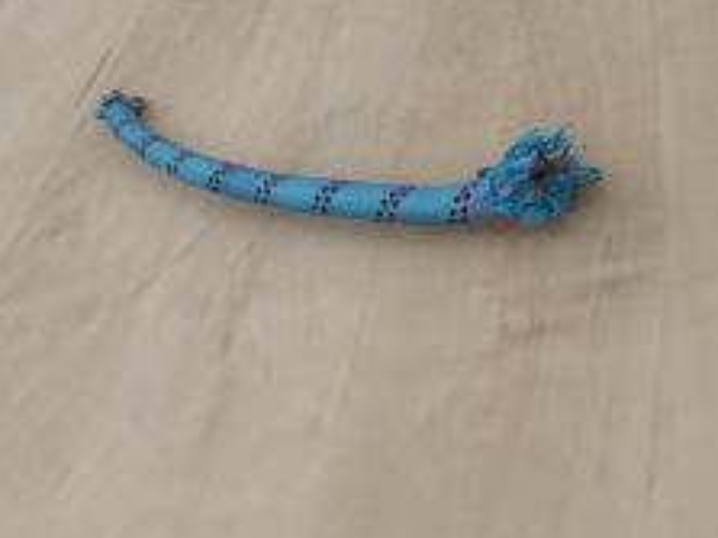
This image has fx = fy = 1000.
For the surface at (x=46, y=339) versus the surface at (x=648, y=330), closer to the camera is the surface at (x=648, y=330).
From the lens, the surface at (x=91, y=523) is about twenty-eight centimetres away.
A straight line from the surface at (x=46, y=339) to the surface at (x=8, y=404) would be three centimetres long.
Measured from the camera, the surface at (x=693, y=201) is twenty-eight centimetres away.
The depth offset of the surface at (x=8, y=404) relative to the surface at (x=310, y=533) is eight centimetres.
The distance between the lens and the surface at (x=590, y=304) is twenty-seven centimetres.
The actual distance between the surface at (x=91, y=523) and the surface at (x=693, y=201) is close to nineteen centimetres.
The Euclidean distance from the surface at (x=590, y=304) to the surface at (x=310, y=533) measures nine centimetres.
